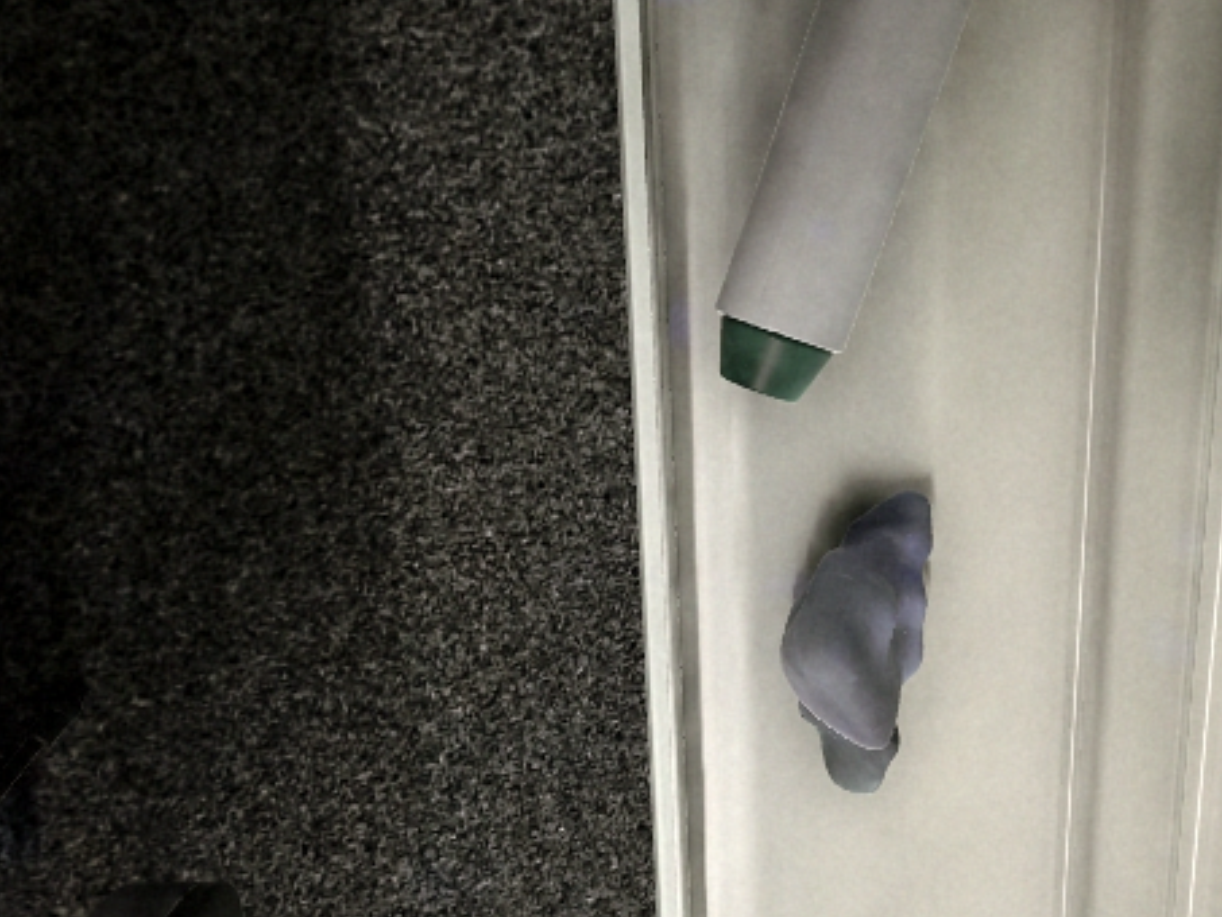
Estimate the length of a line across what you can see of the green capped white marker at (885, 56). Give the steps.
True size ≈ 1.7 cm
Endpoints: (809, 29), (943, 77)
Apparent size = sqrt((943 - 809)^2 + (77 - 29)^2) = 142 px
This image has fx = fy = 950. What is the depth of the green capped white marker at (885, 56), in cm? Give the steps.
Distance = focal length * true size / apparent size = 950 * 1.7 / 142 = 11.4 cm
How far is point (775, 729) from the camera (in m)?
0.146
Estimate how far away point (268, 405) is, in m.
0.729
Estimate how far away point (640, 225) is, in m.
0.573
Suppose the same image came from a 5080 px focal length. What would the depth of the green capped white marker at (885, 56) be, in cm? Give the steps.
Distance = focal length * true size / apparent size = 5080 * 1.7 / 142 = 60.8 cm
